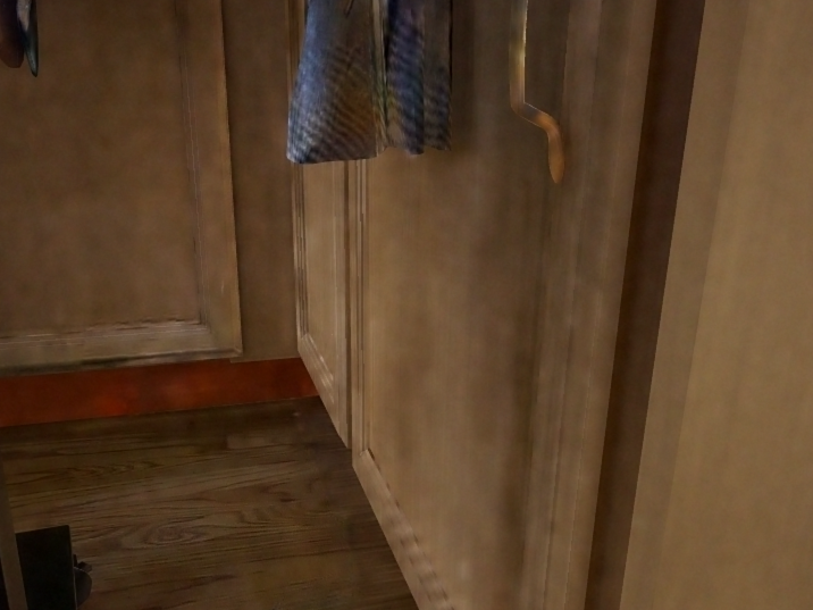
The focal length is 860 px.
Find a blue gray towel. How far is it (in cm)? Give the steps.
Pixel: (375, 2)
Edges: (300, 58), (451, 59)
Span in the image = sqrt((451 - 300)**2 + (59 - 58)**2) = 151 px
True span ~ 9.5 cm
Distance = focal length * true span / span in the image = 860 * 9.5 / 151 = 54.1 cm
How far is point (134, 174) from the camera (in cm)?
112.4
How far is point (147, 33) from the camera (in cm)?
106.6
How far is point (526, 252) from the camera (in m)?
0.466
